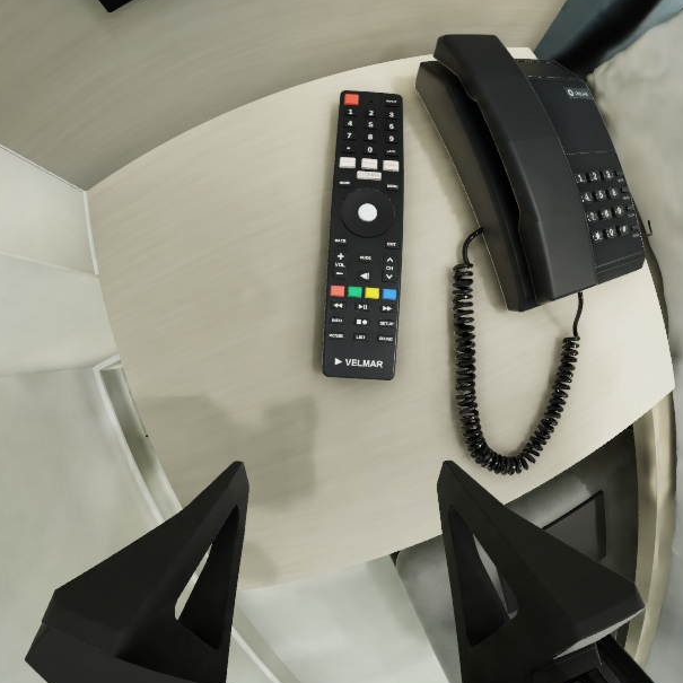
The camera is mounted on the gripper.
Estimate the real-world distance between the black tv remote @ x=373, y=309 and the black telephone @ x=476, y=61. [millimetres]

180 millimetres

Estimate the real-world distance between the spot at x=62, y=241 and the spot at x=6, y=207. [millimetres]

60 millimetres

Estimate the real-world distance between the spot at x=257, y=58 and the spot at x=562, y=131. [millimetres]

225 millimetres

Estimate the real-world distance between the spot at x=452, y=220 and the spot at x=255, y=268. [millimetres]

142 millimetres

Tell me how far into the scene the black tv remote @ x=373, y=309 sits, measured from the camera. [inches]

8.3 inches

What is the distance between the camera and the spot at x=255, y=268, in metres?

0.229 metres

